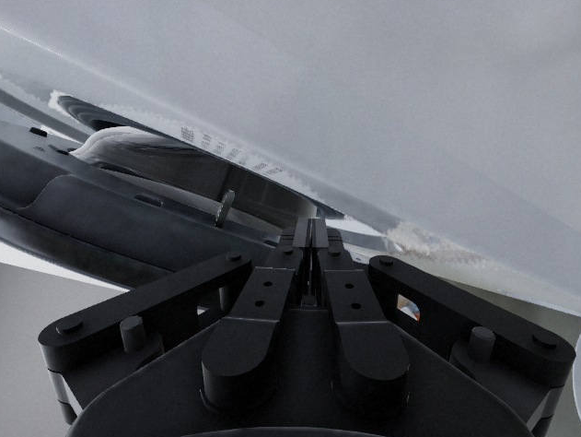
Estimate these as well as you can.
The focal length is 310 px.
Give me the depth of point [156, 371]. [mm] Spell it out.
Sixty-six millimetres
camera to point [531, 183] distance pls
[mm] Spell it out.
One hundred seventy-one millimetres
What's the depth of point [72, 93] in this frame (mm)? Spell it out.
One hundred fifty-three millimetres
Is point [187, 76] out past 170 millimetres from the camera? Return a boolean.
False
